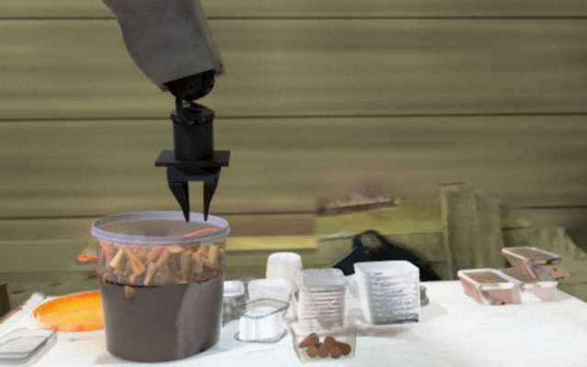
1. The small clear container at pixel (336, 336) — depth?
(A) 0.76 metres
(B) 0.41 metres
A
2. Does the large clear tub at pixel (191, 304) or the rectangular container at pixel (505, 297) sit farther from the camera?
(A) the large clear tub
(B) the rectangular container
B
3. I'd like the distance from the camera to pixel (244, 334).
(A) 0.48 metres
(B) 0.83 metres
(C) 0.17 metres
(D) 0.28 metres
B
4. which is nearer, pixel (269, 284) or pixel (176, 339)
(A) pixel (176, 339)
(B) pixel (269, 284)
A
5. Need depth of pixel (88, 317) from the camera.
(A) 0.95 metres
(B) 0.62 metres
A
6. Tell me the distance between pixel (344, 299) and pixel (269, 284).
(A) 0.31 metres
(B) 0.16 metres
B
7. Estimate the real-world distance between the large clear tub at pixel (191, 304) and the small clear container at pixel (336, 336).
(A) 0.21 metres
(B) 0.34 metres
A
